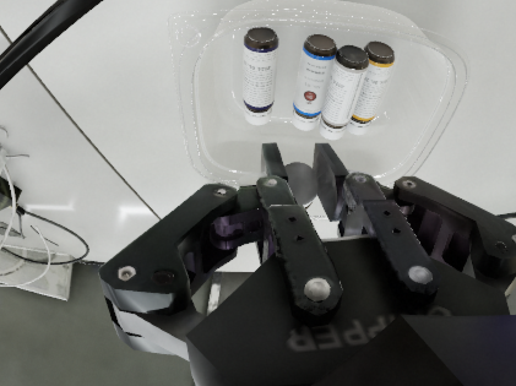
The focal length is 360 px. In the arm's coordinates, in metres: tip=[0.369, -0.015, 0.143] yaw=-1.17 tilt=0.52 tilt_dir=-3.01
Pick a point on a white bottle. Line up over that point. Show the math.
White bottle: at (345, 74)
Where the gripper would land: (295, 34)
Offset right in the image: about 0.034 m
Offset up in the image: about -0.006 m
Image right, in the arm's axes = (cos(yaw), sin(yaw)) = (cos(-1.17), sin(-1.17)) = (0.390, -0.921)
Image up, in the arm's axes = (-sin(yaw), cos(yaw)) = (0.921, 0.390)
Move = offset right * image right + offset up * image up = 0.034 * (0.390, -0.921) + (-0.006) * (0.921, 0.390) = (0.008, -0.034) m
New position = tip + move = (0.369, -0.015) + (0.008, -0.034) = (0.377, -0.049) m
Distance to move = sqrt(0.008^2 + (-0.034)^2) = 0.035 m
Already lined up (within 0.02 m)? 0.035 >= 0.02, so no
